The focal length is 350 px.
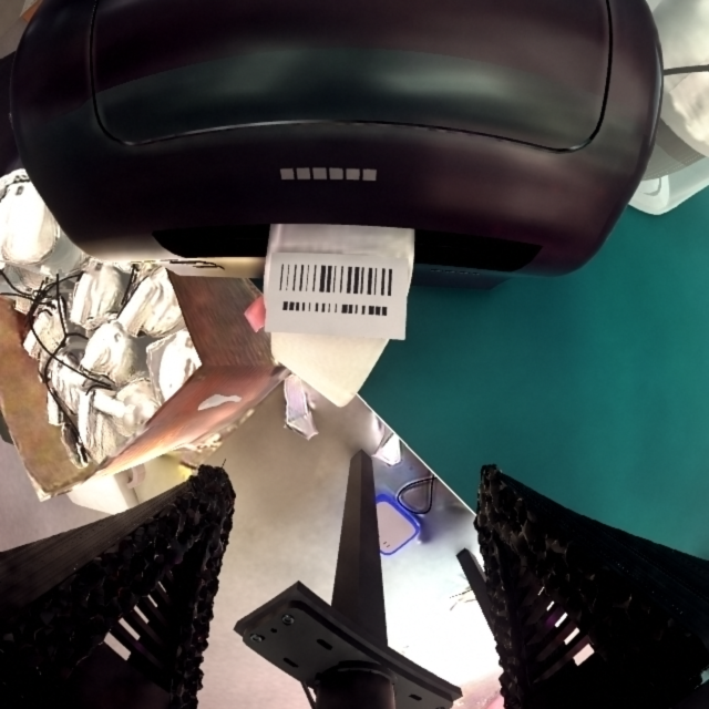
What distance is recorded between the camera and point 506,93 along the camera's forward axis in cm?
6.9

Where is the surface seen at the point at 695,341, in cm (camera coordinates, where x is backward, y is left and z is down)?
(-22.6, -32.5, -1.2)

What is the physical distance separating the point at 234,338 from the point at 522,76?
1.945ft

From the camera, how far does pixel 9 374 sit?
50.7 centimetres

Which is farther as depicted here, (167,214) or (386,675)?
(386,675)

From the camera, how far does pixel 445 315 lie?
23.2 centimetres

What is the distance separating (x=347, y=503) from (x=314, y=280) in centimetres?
56.6

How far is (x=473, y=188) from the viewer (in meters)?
0.10

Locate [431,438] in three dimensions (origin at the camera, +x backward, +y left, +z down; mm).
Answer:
(-231, -52, 57)

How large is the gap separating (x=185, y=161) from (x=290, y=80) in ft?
0.14

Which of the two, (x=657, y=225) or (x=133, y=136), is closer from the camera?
(x=133, y=136)

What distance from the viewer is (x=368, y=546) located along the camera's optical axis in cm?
43.2

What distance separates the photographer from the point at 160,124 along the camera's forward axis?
0.08 meters

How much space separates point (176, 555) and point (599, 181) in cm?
15.2

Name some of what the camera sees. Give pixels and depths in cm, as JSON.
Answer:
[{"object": "white barcode label", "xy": [298, 299], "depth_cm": 13.9}]

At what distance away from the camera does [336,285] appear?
5.44 inches

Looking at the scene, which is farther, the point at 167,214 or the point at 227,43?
the point at 167,214

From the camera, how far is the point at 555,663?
0.138 ft
